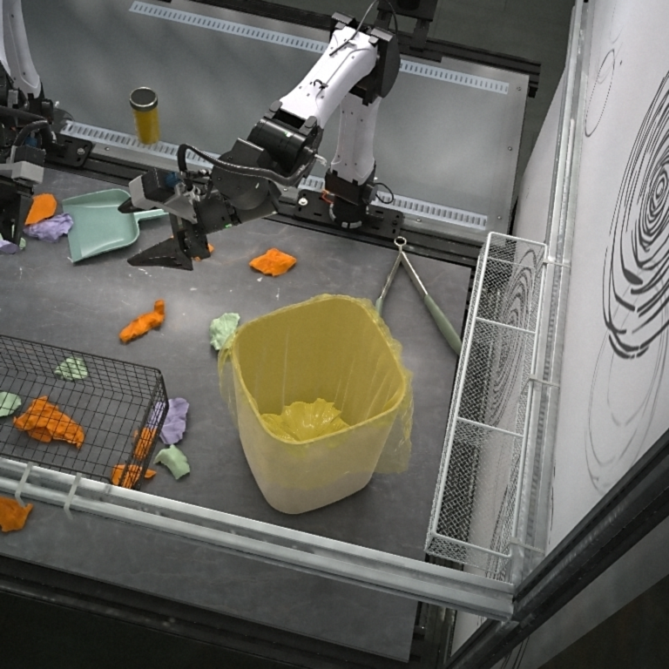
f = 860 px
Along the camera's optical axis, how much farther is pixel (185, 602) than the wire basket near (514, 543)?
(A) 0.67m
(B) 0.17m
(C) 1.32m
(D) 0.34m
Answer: D
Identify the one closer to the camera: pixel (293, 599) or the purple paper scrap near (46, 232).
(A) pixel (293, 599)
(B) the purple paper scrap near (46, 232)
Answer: A
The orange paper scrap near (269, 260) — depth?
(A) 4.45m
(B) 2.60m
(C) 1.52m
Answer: C
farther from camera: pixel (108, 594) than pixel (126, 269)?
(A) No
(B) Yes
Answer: A
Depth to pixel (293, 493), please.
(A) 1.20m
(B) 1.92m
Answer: A
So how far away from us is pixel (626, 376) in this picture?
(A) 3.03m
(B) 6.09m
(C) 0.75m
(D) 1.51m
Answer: C
